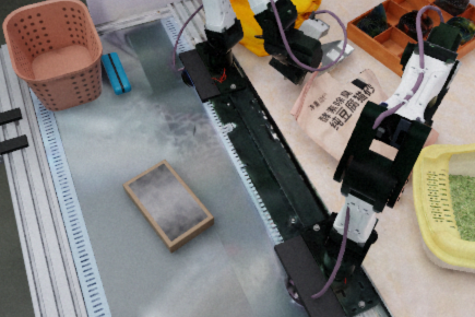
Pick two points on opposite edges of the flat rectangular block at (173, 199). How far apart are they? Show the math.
True size ≈ 11.3 cm
Edge pixels: (146, 220), (189, 188)
Size in the image = √((189 - 146)² + (220 - 188)²) = 54 px
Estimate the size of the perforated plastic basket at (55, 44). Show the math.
True size ≈ 28.9 cm
Edge pixels: (43, 1), (70, 108)
Size in the image = √((70 - 43)² + (108 - 1)²) = 110 px
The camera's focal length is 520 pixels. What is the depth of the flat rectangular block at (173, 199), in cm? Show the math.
Distance = focal length × true size / size in the image = 520 × 11.3 / 54 = 108.8 cm
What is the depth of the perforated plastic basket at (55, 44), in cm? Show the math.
Distance = focal length × true size / size in the image = 520 × 28.9 / 110 = 136.6 cm
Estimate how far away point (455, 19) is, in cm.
147.5
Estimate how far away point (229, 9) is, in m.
1.242
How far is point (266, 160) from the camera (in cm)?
122.4
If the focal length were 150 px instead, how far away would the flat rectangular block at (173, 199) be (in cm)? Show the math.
Distance = focal length × true size / size in the image = 150 × 11.3 / 54 = 31.4 cm
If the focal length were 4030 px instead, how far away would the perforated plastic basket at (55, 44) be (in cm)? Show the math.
Distance = focal length × true size / size in the image = 4030 × 28.9 / 110 = 1058.8 cm
